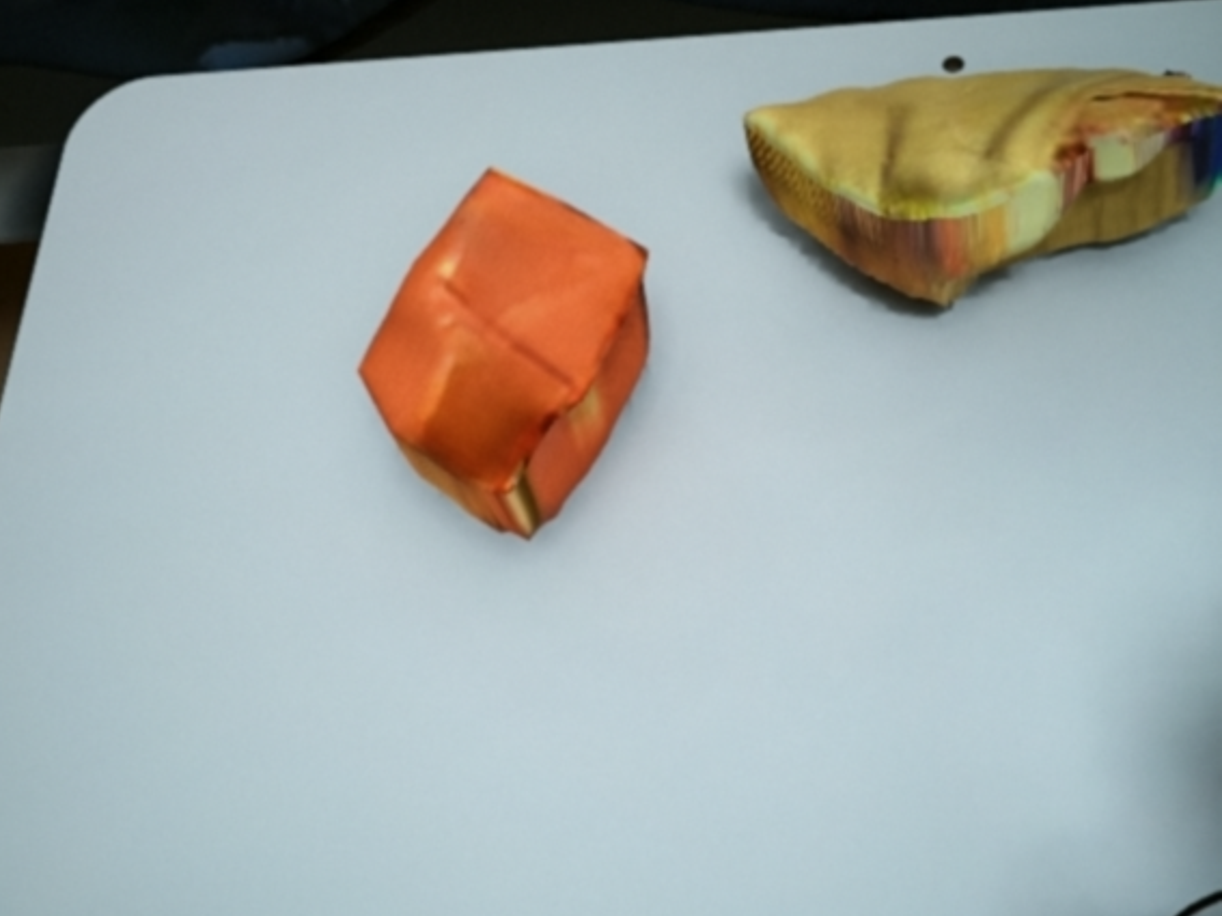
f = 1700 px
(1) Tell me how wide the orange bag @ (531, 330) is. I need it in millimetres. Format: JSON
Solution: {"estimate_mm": 77}
